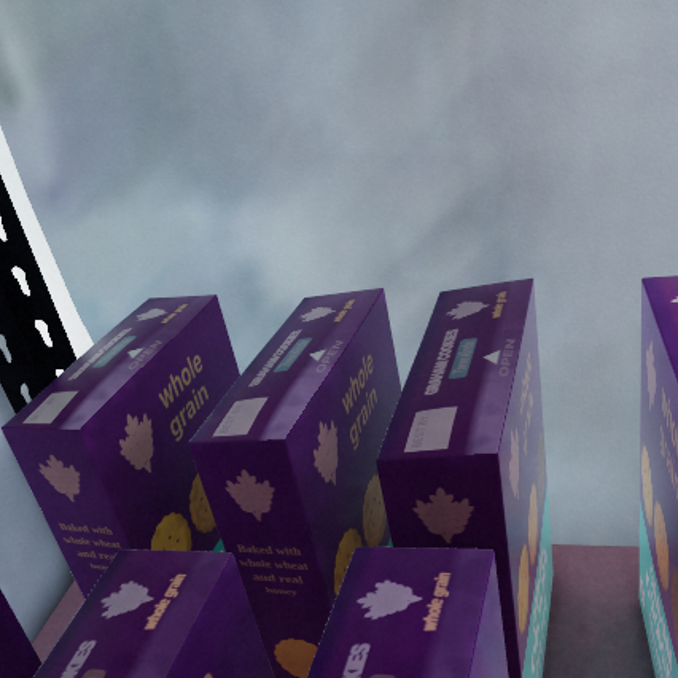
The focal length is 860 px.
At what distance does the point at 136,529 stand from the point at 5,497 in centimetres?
18.4

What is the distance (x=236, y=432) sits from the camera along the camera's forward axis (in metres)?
0.343

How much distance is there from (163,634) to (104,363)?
0.193 m

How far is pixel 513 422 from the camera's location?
1.103 ft

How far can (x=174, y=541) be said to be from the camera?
43.1 cm

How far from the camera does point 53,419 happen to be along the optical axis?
37.8cm

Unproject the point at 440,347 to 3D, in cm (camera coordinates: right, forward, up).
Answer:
(4.4, 37.6, -0.5)

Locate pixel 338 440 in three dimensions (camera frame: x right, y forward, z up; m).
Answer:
(0.000, 0.380, -0.046)

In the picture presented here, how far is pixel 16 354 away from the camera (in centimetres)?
53.9

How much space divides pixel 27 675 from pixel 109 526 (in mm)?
79

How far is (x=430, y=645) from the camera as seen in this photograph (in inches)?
8.92

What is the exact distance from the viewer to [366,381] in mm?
415

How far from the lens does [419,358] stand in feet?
1.225

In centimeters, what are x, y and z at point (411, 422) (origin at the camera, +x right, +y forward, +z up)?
(2.8, 32.9, -3.3)

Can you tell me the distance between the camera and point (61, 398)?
392mm
